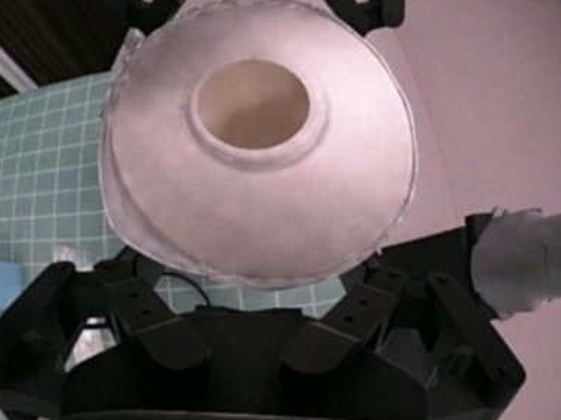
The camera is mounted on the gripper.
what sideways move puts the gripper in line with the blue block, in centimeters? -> Left 37.8 cm.
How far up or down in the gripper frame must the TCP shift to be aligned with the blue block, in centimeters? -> Down 15.8 cm.
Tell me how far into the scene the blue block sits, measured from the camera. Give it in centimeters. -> About 34.2 cm.
